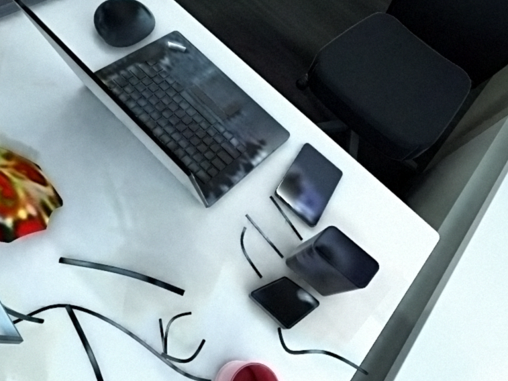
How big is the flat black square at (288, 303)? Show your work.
True span ≈ 7.3 cm
Edges: (267, 283), (303, 317)
Span in pixels = sqrt((303 - 267)^2 + (317 - 283)^2) = 50 px
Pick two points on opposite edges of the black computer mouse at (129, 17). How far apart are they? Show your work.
True span ≈ 11.9 cm
Edges: (98, 33), (148, 8)
Span in pixels = sqrt((148 - 98)^2 + (33 - 8)^2) = 56 px
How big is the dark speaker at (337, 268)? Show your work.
True span ≈ 11.1 cm
Edges: (305, 241), (361, 288)
Span in pixels = sqrt((361 - 305)^2 + (288 - 241)^2) = 73 px
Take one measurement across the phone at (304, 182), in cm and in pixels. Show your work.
True span ≈ 9.6 cm
Edges: (287, 171), (330, 198)
Span in pixels = sqrt((330 - 287)^2 + (198 - 171)^2) = 51 px
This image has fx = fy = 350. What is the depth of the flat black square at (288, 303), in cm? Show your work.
Depth = focal length * true span / span in pixels = 350 * 7.3 / 50 = 51.1 cm
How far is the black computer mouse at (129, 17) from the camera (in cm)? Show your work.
Depth = focal length * true span / span in pixels = 350 * 11.9 / 56 = 74.4 cm
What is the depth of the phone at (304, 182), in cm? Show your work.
Depth = focal length * true span / span in pixels = 350 * 9.6 / 51 = 65.9 cm
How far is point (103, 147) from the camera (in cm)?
62.3
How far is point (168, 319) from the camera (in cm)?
52.4
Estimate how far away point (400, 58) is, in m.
1.306
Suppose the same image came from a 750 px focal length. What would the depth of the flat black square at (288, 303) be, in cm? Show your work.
Depth = focal length * true span / span in pixels = 750 * 7.3 / 50 = 109.5 cm
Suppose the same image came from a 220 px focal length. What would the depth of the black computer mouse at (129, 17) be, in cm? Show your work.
Depth = focal length * true span / span in pixels = 220 * 11.9 / 56 = 46.8 cm
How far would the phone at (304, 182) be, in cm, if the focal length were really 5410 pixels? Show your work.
Depth = focal length * true span / span in pixels = 5410 * 9.6 / 51 = 1018.4 cm
